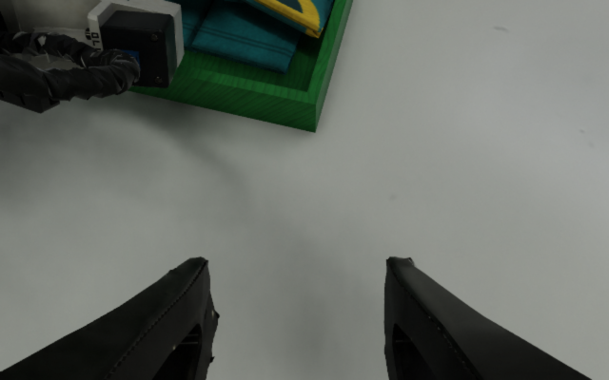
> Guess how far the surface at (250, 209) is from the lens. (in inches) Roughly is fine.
roughly 13 inches
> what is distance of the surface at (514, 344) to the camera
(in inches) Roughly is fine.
roughly 2 inches
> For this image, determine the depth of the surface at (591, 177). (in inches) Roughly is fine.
roughly 13 inches
